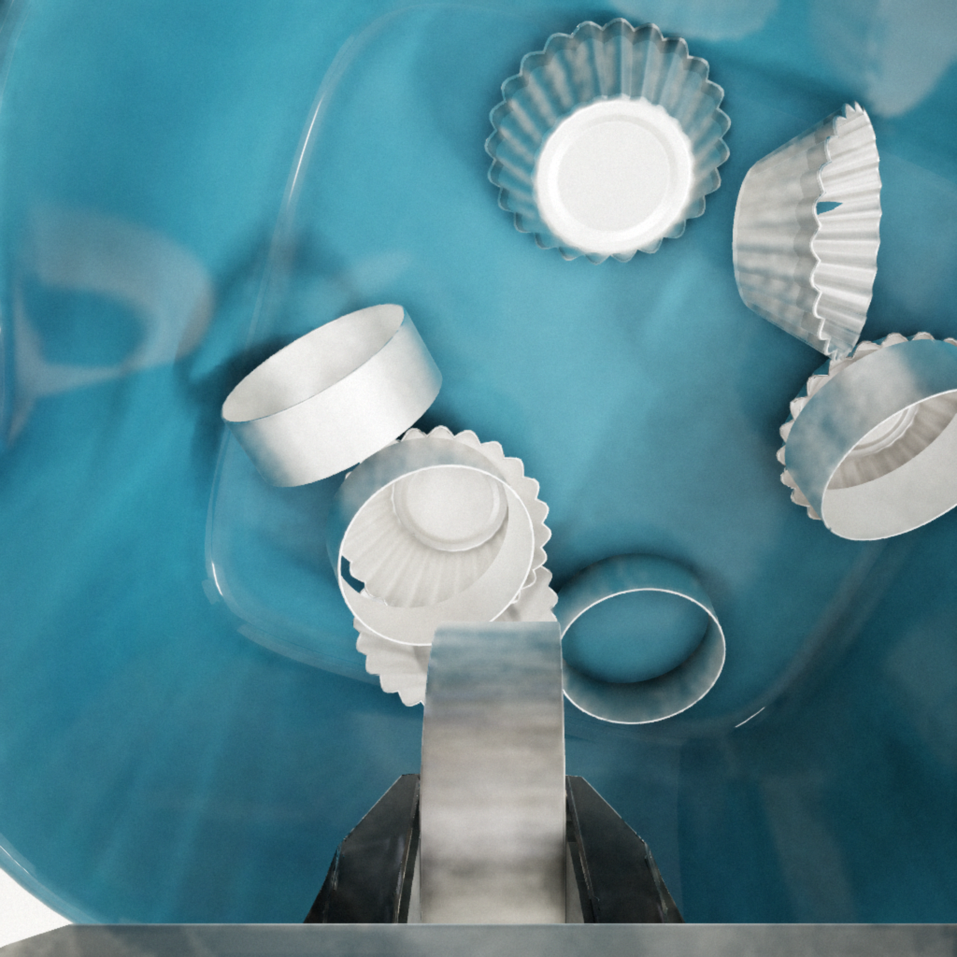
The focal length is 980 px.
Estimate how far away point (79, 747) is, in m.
0.227
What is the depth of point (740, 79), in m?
0.213
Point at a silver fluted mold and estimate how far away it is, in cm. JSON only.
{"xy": [782, 193], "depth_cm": 19.6}
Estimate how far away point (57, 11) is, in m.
0.132
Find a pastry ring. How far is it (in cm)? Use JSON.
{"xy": [817, 441], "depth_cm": 21.8}
